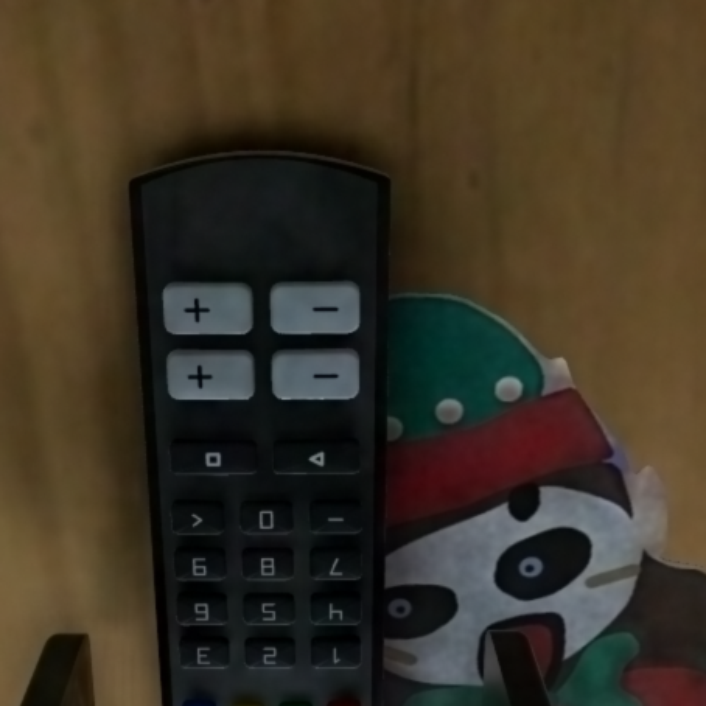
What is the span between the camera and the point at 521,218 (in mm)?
148

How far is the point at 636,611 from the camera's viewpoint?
176mm

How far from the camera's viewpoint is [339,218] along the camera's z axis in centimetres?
13.3

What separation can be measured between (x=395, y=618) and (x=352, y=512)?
3.6 centimetres

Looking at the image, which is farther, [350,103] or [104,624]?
[104,624]

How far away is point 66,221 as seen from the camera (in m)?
0.14

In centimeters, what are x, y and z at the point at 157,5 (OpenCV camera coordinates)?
(-2.8, -4.9, 13.4)

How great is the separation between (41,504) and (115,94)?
0.07 metres

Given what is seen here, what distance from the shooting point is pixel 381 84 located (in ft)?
0.46

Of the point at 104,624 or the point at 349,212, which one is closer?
the point at 349,212

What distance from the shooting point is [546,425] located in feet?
0.53

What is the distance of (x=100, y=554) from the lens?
16.7 cm

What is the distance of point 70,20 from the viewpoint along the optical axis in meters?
0.14

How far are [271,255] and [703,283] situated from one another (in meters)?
0.07

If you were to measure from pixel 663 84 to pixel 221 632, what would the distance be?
0.11m

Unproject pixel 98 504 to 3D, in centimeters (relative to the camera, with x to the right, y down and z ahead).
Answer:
(-4.3, 2.6, 16.4)

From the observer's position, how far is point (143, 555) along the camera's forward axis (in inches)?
6.60

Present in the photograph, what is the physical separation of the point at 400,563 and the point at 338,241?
6.4cm

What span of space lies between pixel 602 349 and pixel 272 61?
6.8 centimetres

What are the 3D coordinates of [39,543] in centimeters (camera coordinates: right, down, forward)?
(-5.4, 3.3, 16.6)
